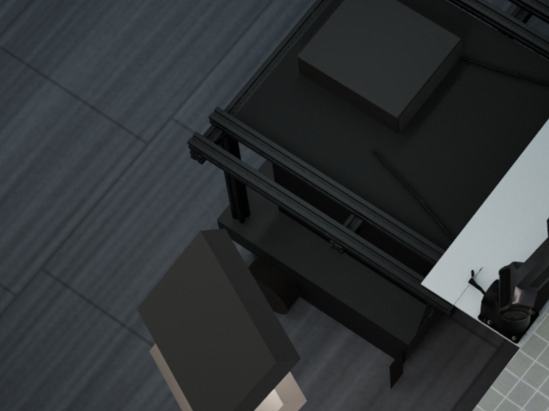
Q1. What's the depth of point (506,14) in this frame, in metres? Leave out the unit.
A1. 4.69

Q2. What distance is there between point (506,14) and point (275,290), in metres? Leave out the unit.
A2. 0.88

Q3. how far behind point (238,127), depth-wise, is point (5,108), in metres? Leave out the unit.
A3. 0.90

